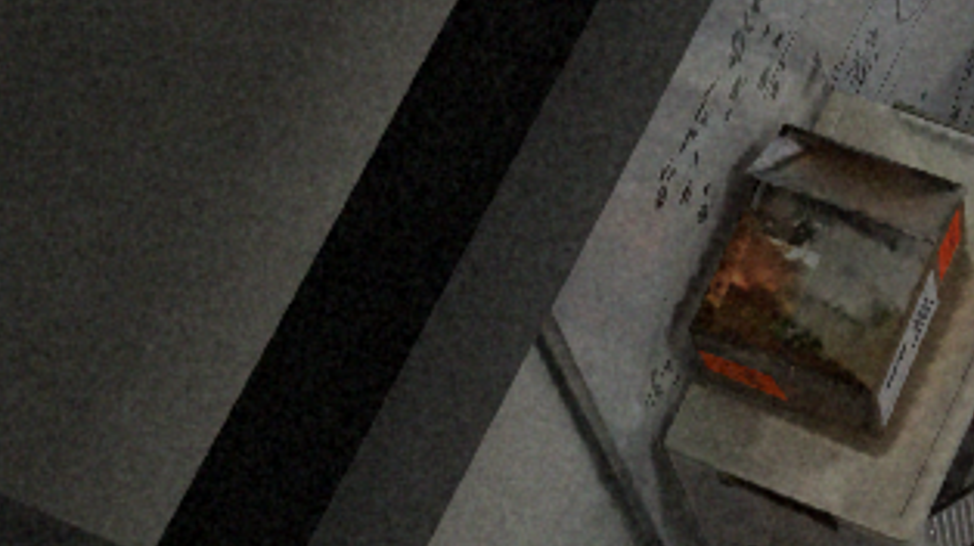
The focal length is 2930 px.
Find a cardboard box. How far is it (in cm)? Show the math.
Location: (826, 234)
Edge pixels: (783, 409), (875, 155)
Size in pixels = √((875 − 783)² + (409 − 155)²) = 270 px
Physical size ≈ 29.3 cm
Distance = focal length × physical size / size in pixels = 2930 × 29.3 / 270 = 318.0 cm
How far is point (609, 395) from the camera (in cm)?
302.8
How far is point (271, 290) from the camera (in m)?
2.21
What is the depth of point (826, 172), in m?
3.10
